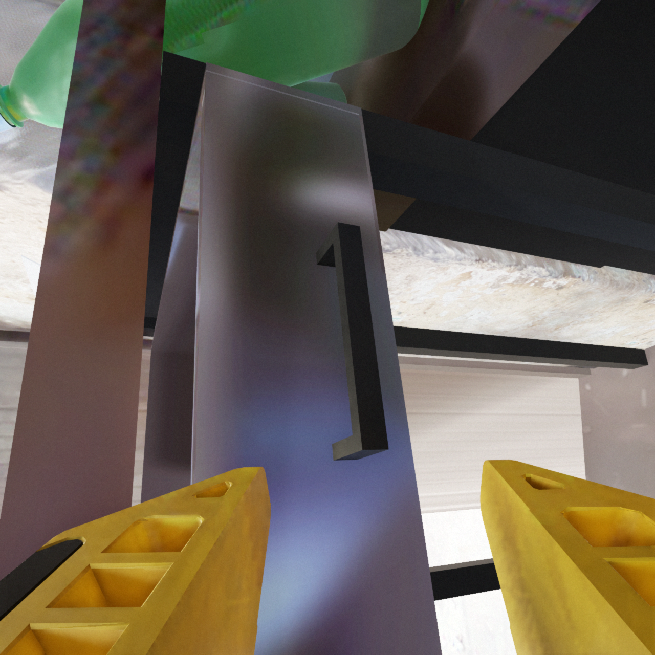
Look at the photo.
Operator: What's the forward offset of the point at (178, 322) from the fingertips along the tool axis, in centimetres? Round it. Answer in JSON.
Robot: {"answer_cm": 36}
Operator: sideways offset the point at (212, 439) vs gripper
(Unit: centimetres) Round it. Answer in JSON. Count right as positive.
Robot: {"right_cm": -5}
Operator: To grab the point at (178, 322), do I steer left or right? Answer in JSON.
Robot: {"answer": "left"}
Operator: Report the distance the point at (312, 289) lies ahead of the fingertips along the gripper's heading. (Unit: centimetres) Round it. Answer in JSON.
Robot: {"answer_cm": 11}
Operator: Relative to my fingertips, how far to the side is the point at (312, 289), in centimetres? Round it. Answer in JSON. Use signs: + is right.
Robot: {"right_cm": -2}
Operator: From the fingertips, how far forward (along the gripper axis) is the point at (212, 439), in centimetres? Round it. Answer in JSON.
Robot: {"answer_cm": 5}
